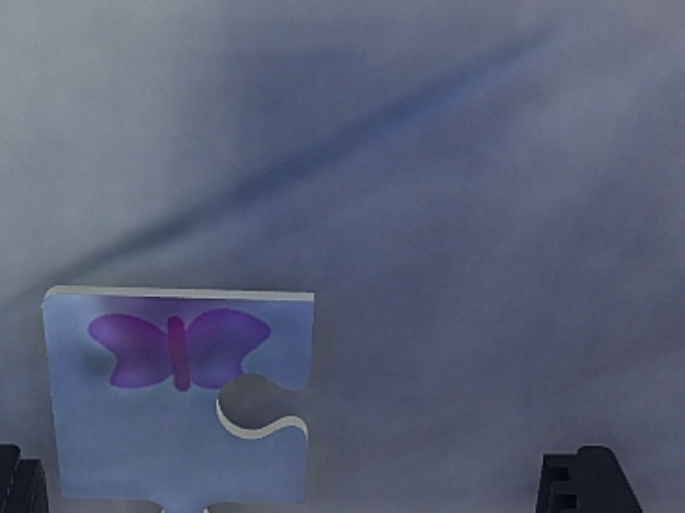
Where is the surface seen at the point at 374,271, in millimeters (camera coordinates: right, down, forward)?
(3, 2, 119)

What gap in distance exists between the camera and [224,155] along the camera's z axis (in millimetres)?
112

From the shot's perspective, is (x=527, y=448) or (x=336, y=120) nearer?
(x=336, y=120)

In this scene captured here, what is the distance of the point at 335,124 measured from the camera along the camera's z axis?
4.33 inches

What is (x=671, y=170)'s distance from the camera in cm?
11.4

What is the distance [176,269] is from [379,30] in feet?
0.11

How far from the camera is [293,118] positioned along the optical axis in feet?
0.36

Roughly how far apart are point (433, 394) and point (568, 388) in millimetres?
15

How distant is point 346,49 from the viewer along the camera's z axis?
106 mm

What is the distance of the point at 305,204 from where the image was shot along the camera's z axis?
11.5cm

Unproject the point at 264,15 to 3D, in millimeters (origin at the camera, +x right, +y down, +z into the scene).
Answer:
(-7, -23, 104)

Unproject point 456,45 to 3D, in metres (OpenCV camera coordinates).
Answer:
(0.011, -0.020, 0.106)

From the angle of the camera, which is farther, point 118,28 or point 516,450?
point 516,450

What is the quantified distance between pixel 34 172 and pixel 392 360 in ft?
0.15

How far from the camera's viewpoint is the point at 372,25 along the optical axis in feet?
0.34

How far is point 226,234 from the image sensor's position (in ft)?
0.38

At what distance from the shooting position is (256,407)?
12.9 cm

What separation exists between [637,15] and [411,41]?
0.02 m

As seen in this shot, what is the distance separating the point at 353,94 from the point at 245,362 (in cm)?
3.3

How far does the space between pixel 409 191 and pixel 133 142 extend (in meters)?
0.03
